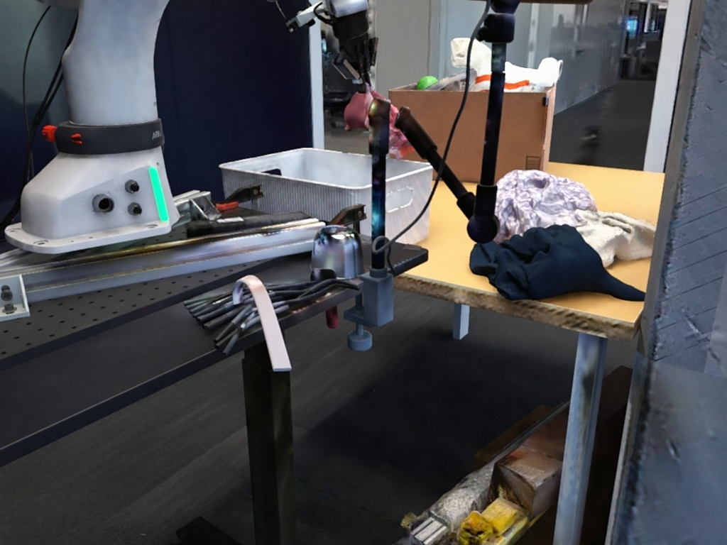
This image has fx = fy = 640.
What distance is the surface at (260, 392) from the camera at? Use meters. 1.2 m
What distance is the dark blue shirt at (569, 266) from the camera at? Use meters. 1.0 m
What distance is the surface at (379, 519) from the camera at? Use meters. 1.6 m
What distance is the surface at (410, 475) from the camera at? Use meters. 1.8 m
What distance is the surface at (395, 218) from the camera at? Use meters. 1.3 m
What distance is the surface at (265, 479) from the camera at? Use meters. 1.2 m
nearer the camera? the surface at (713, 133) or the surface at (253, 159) The surface at (713, 133)
